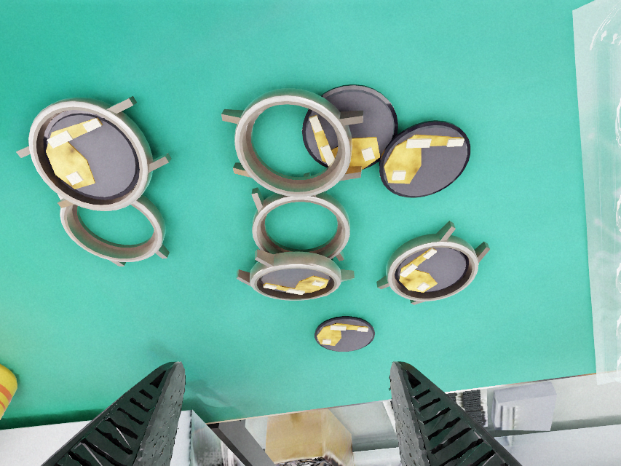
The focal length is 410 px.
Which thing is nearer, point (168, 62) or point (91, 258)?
point (168, 62)

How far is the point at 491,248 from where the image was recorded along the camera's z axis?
0.206 m

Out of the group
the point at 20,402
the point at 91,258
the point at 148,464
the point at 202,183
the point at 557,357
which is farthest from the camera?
the point at 20,402

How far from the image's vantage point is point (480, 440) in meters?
0.093

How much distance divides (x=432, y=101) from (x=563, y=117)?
0.169 feet

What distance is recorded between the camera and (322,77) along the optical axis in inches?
5.82

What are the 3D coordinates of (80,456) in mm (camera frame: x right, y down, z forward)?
(-49, 47, 88)

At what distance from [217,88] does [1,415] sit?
27.6cm

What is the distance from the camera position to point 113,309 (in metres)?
0.239

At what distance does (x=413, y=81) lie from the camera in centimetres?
14.9

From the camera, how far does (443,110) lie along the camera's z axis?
156 mm

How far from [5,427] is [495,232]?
41.2cm

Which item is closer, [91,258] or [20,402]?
[91,258]

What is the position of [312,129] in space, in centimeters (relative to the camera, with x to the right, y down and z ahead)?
(0.1, -3.9, 15.7)

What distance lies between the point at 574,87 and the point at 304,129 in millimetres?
99

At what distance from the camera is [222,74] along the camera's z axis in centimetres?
14.7

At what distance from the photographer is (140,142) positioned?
15.4 cm
